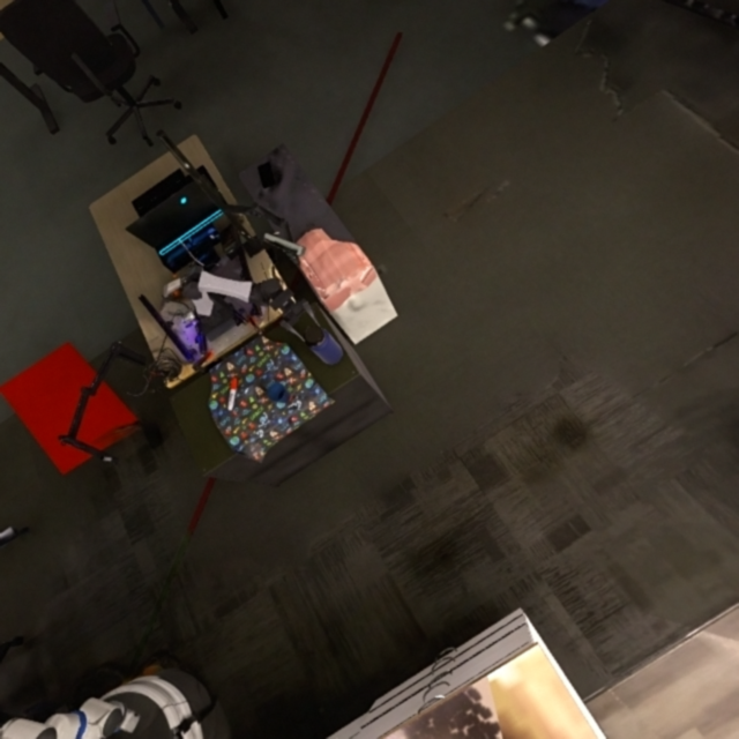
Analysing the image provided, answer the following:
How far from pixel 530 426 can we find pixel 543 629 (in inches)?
36.30

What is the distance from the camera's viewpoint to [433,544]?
2422mm

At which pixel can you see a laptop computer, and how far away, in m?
(183,208), 2.149 m

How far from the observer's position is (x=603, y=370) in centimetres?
246.7

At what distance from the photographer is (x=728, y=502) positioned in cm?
217.8

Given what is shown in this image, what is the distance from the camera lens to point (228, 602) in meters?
2.583

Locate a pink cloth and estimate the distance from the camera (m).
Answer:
(331,268), 2.263 m

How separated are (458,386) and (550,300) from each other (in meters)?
0.673

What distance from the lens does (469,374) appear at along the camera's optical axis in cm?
262.4

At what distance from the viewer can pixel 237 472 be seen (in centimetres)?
217.9

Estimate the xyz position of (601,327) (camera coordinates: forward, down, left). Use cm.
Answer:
(253.1, -21.7, -119.3)

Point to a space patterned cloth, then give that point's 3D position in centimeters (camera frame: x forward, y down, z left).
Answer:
(251, 428), at (199.6, 24.2, 48.1)

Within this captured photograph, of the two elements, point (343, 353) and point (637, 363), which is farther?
point (637, 363)

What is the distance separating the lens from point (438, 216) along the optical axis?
294.9cm

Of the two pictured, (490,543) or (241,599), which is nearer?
(490,543)

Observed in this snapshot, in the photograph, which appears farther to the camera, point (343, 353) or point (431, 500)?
point (431, 500)

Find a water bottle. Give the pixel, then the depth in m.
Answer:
[327, 346], 1.840 m

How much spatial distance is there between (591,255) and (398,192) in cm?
120.3

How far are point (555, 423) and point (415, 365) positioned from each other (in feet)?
2.570

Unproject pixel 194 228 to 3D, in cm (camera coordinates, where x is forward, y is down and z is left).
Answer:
(225.8, -65.0, 80.4)

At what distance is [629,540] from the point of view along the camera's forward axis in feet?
7.302
